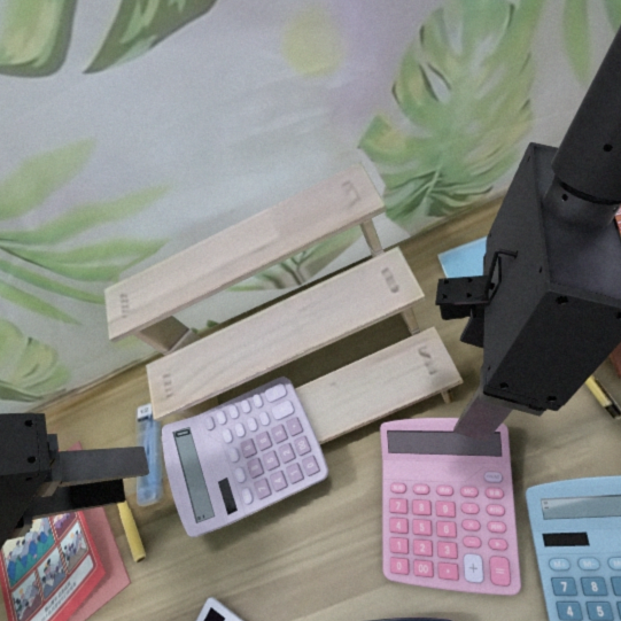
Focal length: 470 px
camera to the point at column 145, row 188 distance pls 18.5 inches
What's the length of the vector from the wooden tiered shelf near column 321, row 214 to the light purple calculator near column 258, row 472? 10.2 inches
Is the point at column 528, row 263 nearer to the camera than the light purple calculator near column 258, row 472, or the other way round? The point at column 528, row 263
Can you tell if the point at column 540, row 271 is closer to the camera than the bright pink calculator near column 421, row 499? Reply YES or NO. YES
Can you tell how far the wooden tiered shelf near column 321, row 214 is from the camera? 17.7 inches
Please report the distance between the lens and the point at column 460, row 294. 12.6 inches
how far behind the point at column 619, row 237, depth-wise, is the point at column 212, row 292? 8.2 inches
